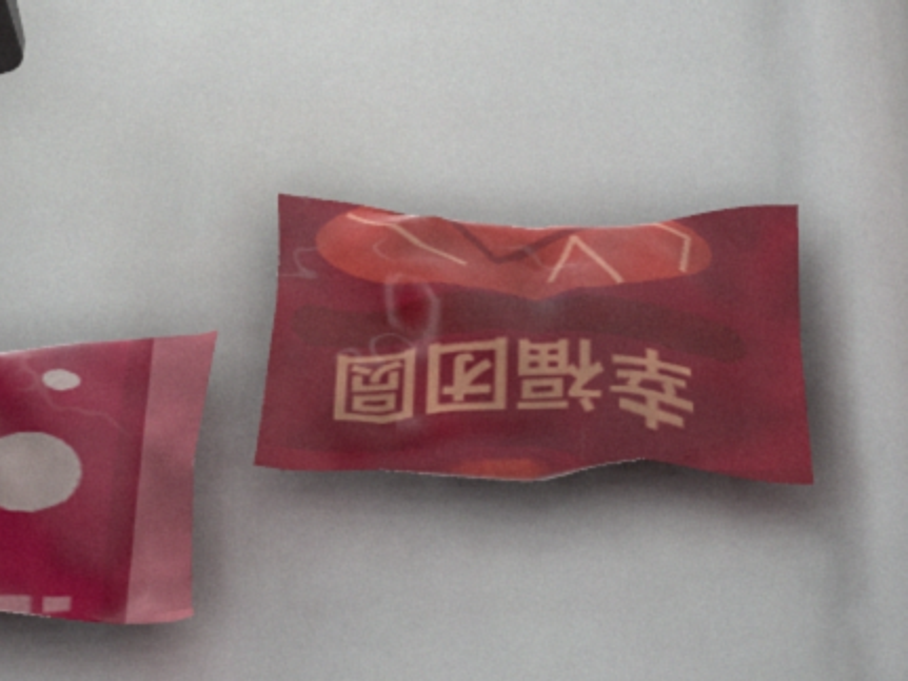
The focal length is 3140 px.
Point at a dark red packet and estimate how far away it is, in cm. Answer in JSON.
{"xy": [437, 372], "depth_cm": 41.7}
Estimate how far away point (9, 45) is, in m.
0.42
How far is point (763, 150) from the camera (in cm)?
45.8
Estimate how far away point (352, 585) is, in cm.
41.0
